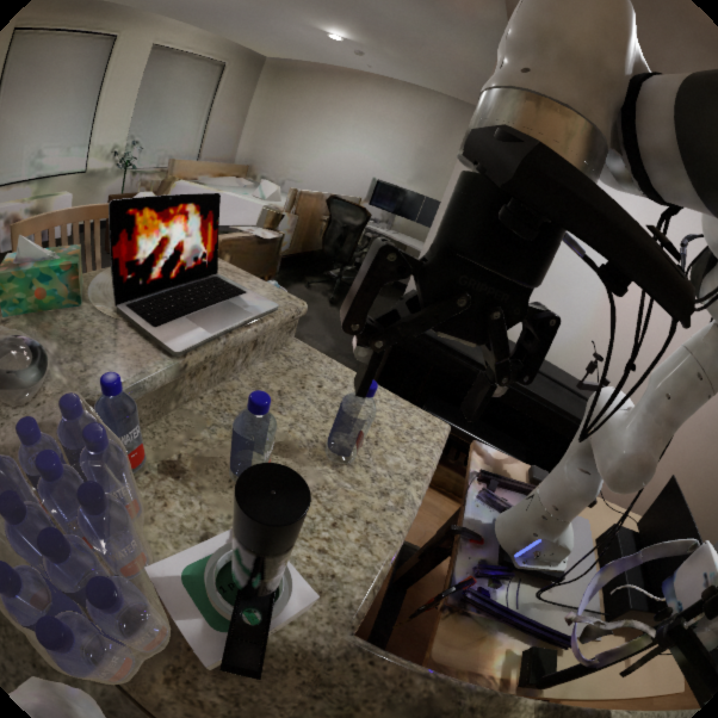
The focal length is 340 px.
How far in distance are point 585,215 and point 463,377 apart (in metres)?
1.510

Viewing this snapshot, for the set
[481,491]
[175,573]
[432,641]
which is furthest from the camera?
[481,491]

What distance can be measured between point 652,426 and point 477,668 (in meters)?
0.523

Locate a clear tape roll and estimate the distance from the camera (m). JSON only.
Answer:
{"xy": [218, 556], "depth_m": 0.307}

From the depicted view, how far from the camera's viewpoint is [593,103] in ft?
0.359

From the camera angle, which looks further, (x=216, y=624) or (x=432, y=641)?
(x=432, y=641)

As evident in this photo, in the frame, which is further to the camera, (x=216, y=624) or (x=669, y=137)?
(x=216, y=624)

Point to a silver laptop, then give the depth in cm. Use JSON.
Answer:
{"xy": [160, 242], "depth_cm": 61.2}

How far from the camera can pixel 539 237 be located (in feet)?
0.502

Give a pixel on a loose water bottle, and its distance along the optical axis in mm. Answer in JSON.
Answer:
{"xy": [248, 445], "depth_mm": 436}

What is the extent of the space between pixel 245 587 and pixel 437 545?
0.551m

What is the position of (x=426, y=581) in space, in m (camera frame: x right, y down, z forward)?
(0.296, 0.984, 1.243)

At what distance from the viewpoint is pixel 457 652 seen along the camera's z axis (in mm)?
429

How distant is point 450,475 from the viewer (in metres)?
1.862

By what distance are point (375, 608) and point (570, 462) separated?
103.0 centimetres

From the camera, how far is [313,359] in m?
0.869

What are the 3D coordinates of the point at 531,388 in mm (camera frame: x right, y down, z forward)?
(804, 137, 1425)

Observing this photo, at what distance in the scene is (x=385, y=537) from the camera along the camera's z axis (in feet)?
1.642

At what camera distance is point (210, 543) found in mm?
341

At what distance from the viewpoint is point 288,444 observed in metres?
0.608

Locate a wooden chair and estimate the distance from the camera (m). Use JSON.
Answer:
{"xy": [74, 214], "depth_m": 0.759}
